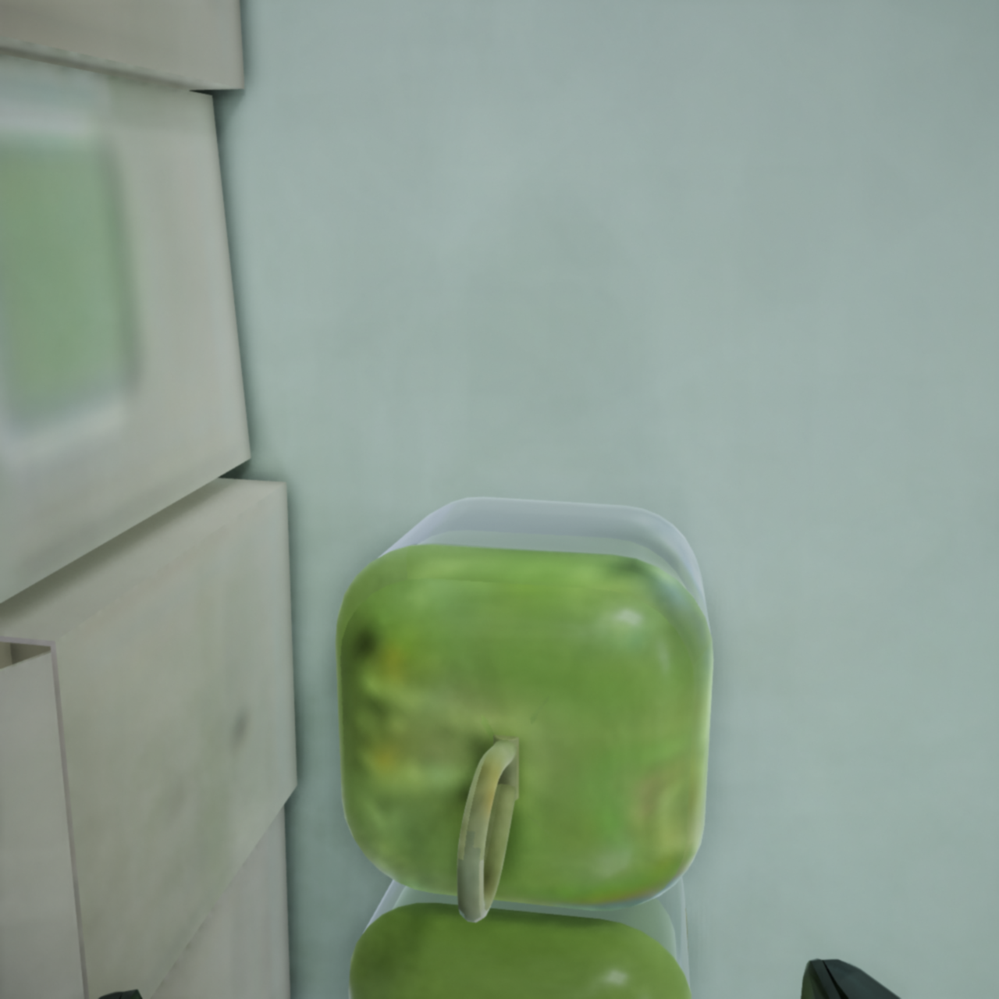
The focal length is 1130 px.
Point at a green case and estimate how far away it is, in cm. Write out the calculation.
Location: (525, 751)
Opposite edges: (338, 726), (708, 746)
Span in pixels = sqrt((708 - 338)^2 + (746 - 726)^2) = 371 px
True span ≈ 4.4 cm
Depth = focal length * true span / span in pixels = 1130 * 4.4 / 371 = 13.4 cm
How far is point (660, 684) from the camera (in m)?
0.126
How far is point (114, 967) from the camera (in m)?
0.128
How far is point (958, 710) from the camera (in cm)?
16.5
